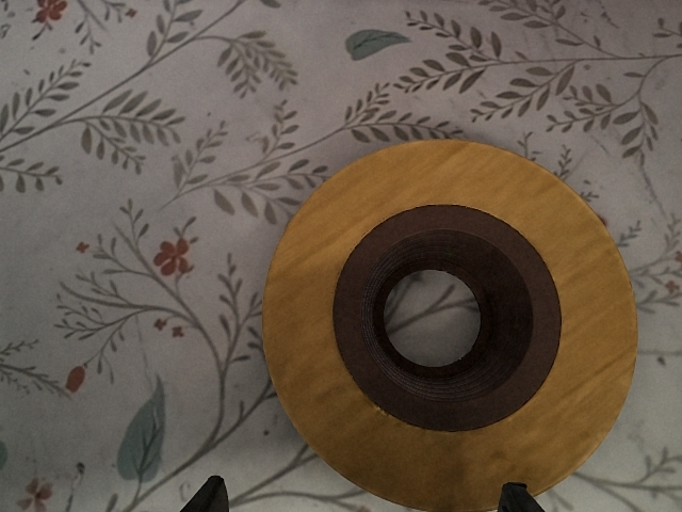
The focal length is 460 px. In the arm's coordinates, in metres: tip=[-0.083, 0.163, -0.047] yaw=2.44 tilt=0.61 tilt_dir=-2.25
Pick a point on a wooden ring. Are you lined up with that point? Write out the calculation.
Wooden ring: pixel (416, 458)
Going straight down, the gripper lands at: (362, 475)
Error right in the image ≈ 0.013 m
Error up in the image ≈ 0.005 m
Image right, in the arm's axes = (cos(yaw), sin(yaw)) = (cos(2.44), sin(2.44)) = (-0.764, 0.645)
Image up, in the arm's axes = (-sin(yaw), cos(yaw)) = (-0.645, -0.764)
Move = error right · image right + error up · image up = 0.013 · (-0.764, 0.645) + 0.005 · (-0.645, -0.764) = (-0.013, 0.005) m
Goal = tip + move = (-0.083, 0.163) + (-0.013, 0.005) = (-0.096, 0.168) m
Distance to move = √((-0.013)² + 0.005²) = 0.014 m
Lined up (within 0.02 m)? 0.014 < 0.02, so yes
